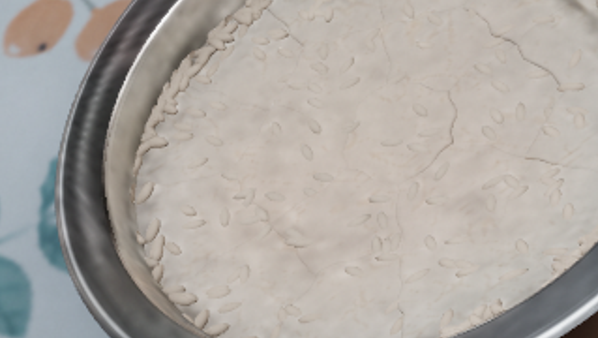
Of the pair the surface at <81, 121> and the surface at <21, 6>, the one farther out is the surface at <21, 6>.
The camera depth at the surface at <297, 94> is 34.1 centimeters.
Measured from the camera, the surface at <244, 245> is 32.2 centimeters away.
